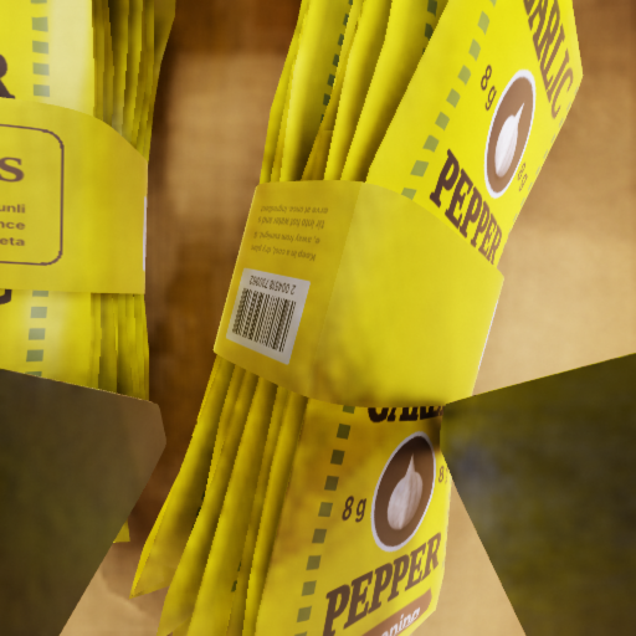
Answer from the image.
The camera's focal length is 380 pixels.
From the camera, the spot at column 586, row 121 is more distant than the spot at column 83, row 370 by 5.3 centimeters.
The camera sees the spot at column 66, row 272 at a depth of 7.1 centimeters.
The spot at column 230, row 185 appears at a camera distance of 11.9 centimeters.
